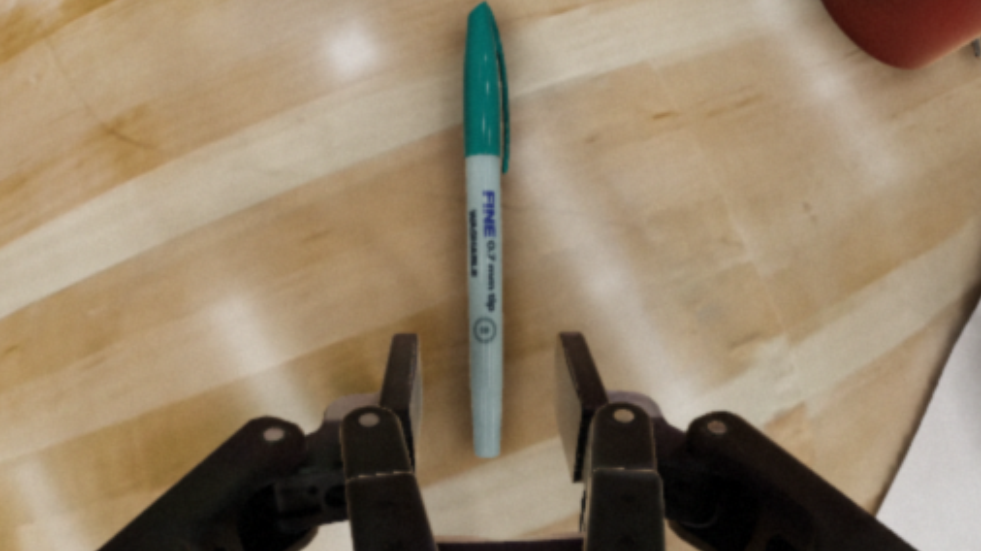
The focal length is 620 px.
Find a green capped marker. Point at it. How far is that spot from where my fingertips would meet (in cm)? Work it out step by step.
Where the fingertips would meet: pixel (487, 361), depth: about 16.4 cm
Green capped marker: pixel (483, 284), depth: about 18.3 cm
Forward = object depth - fingertip depth = 18.3 - 16.4 = 1.9 cm
Right of the fingertips: about 0.0 cm
Down from the fingertips: about -2.0 cm
Straight-line distance = sqrt(forward^2 + right^2 + down^2) = sqrt(1.9^2 + 0.0^2 + (-2.0)^2) = 2.8 cm
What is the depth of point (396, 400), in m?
0.13
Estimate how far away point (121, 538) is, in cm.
8.1
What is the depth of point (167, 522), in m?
0.09
